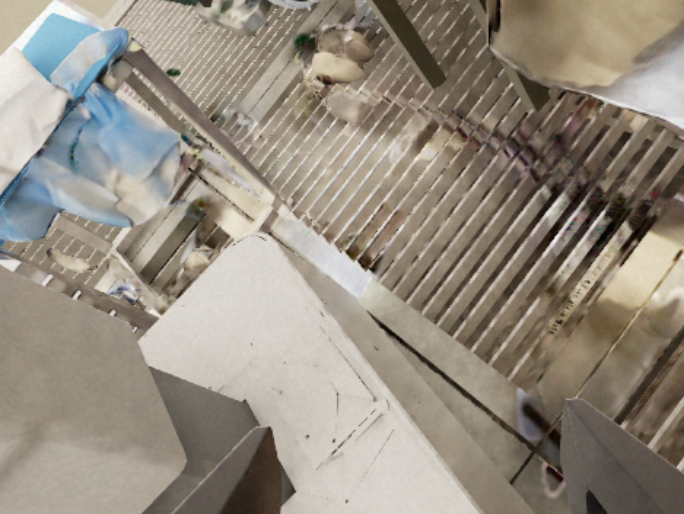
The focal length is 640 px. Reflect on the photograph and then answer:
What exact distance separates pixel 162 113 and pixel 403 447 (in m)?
0.957

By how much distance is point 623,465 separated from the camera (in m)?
0.079

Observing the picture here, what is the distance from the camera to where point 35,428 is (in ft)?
1.201

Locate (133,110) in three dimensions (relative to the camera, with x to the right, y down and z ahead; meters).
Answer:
(-0.289, -0.204, 0.910)

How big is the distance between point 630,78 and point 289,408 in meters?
0.465

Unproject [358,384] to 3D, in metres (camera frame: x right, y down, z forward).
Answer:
(0.015, 0.119, 0.592)

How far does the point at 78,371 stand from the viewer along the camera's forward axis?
0.439 metres

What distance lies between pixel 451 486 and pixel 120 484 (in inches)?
9.66

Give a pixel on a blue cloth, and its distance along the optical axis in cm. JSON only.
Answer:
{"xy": [111, 148], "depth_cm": 90.8}

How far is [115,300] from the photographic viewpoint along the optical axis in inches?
39.70

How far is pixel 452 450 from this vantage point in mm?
575

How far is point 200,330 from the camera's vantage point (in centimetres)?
74.5

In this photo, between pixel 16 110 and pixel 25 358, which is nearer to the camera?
pixel 25 358

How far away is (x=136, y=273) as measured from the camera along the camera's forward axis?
4.151 feet

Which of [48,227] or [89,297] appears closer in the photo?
[48,227]

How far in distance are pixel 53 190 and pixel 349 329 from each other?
1.563ft

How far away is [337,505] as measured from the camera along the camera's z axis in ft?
1.800

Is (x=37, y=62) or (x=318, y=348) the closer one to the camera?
(x=318, y=348)
